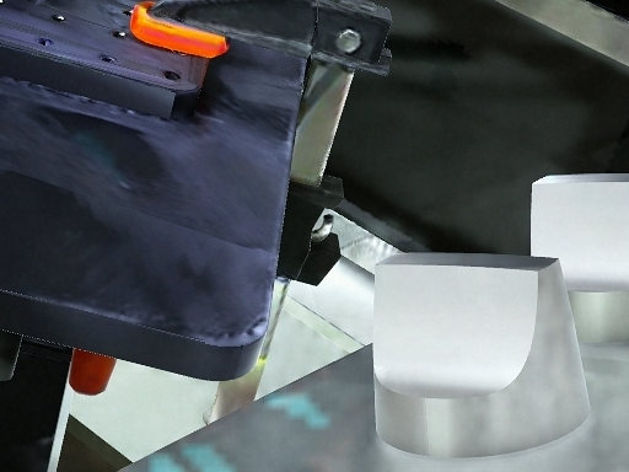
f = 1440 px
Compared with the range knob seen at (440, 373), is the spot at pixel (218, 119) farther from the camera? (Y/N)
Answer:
Y
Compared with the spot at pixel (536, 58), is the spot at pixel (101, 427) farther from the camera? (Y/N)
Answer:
Y
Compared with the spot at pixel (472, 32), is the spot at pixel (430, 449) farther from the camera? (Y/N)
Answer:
N
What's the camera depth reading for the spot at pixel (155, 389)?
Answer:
Roughly 53.7 inches
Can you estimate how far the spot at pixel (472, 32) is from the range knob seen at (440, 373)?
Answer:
Roughly 35.2 inches
